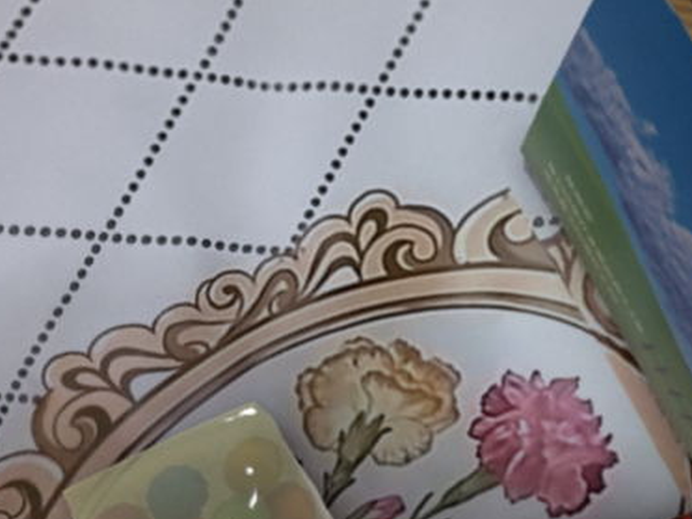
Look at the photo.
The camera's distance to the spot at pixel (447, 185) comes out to 21.6 cm.
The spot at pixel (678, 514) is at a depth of 19.0 cm.
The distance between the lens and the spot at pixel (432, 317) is 21.3 cm.
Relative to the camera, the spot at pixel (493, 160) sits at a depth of 21.3 cm.
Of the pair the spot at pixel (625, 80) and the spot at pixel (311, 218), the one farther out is the spot at pixel (311, 218).
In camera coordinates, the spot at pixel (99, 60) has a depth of 22.5 cm.
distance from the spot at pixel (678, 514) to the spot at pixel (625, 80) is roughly 14.9 cm
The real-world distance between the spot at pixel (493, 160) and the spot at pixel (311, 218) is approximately 6.6 cm.
